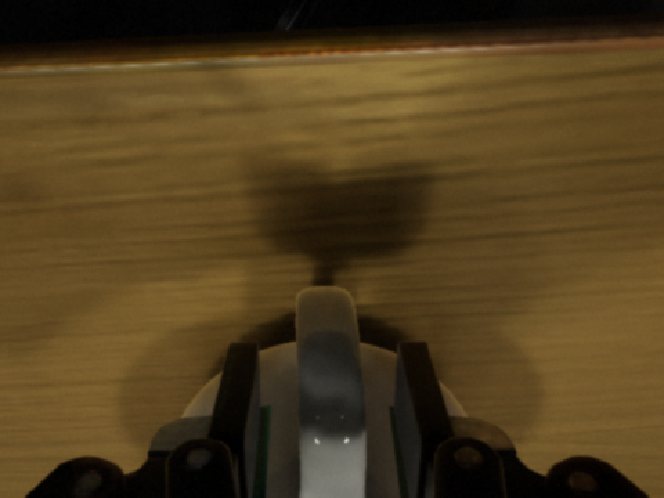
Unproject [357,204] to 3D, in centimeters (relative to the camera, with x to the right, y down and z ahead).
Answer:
(0.8, -1.4, 20.0)

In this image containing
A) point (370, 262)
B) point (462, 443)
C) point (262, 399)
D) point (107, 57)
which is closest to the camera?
point (462, 443)

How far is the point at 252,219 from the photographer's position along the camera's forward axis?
0.20 m

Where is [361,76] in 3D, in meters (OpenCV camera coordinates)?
(0.008, -0.047, 0.174)

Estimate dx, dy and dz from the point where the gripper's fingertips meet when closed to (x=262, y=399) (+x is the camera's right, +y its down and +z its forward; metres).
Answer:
(-0.020, 0.015, 0.033)

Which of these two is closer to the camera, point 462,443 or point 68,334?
point 462,443

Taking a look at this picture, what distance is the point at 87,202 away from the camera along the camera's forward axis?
197mm

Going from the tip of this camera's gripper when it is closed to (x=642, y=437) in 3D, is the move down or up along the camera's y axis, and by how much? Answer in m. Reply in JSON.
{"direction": "down", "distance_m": 0.052}

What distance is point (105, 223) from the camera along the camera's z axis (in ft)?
0.67

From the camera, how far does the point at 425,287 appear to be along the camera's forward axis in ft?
0.73

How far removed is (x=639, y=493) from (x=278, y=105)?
126mm

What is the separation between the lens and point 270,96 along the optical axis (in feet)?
0.58

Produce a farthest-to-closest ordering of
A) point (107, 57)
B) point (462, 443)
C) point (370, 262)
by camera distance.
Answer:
point (370, 262)
point (107, 57)
point (462, 443)

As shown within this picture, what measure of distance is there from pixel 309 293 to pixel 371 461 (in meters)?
0.05

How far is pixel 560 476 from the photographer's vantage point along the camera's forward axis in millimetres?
112

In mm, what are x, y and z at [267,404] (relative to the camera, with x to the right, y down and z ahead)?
(-20, 47, 192)

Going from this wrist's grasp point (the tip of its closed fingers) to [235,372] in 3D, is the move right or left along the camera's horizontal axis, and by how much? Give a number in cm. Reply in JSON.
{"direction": "left", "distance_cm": 2.0}

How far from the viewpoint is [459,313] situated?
0.23 m

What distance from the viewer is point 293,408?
7.41 inches

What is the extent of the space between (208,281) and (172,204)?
0.03 metres

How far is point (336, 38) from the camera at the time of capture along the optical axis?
0.18 metres

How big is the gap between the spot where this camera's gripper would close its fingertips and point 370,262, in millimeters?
62

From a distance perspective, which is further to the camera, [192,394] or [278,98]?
[192,394]

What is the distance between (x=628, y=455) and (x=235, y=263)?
204 millimetres

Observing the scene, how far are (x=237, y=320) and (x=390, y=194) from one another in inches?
3.00

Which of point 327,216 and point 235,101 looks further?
point 327,216

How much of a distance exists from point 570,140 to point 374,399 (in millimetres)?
96
